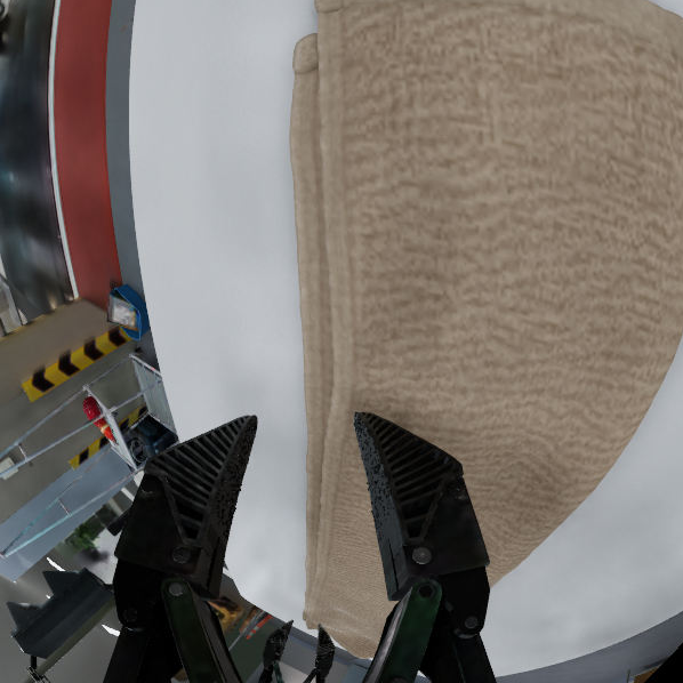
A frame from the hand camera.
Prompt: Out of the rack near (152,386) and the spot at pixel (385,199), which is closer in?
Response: The spot at pixel (385,199)

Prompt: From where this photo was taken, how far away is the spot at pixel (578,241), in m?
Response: ~0.092 m

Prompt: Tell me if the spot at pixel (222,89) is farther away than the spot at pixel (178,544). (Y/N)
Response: Y

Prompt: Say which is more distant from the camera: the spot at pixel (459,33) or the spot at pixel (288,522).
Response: The spot at pixel (288,522)

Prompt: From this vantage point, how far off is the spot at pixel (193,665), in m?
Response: ~0.046 m

